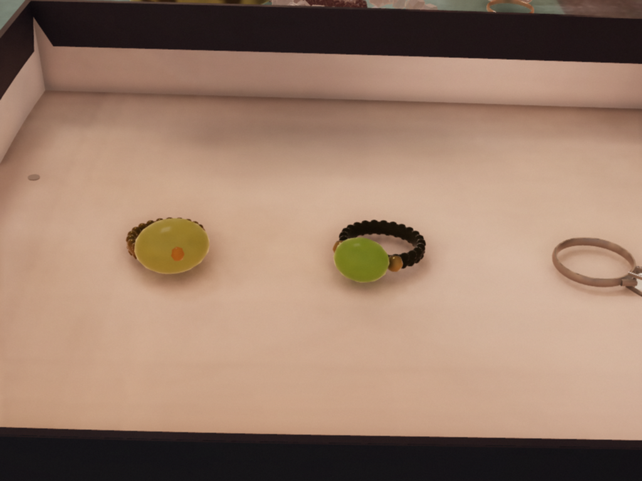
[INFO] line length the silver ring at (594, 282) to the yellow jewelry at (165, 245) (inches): 3.8
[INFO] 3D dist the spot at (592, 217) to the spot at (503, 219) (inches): 0.9
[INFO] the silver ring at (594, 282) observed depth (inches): 9.6
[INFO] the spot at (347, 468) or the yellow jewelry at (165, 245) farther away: yellow jewelry at (165, 245)
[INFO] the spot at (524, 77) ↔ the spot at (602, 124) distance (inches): 1.1
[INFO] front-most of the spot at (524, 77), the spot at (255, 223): spot at (255, 223)
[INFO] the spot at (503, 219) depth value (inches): 10.8
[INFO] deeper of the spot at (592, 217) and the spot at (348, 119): spot at (348, 119)
